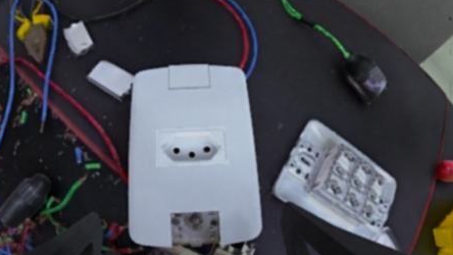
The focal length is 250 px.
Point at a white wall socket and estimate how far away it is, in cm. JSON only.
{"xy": [185, 187], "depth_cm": 13.9}
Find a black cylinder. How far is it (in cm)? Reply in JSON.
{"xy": [26, 194], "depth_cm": 16.5}
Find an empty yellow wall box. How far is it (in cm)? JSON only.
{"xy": [448, 234], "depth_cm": 15.3}
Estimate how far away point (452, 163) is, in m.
0.179
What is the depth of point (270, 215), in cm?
18.7
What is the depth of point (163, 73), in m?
0.161
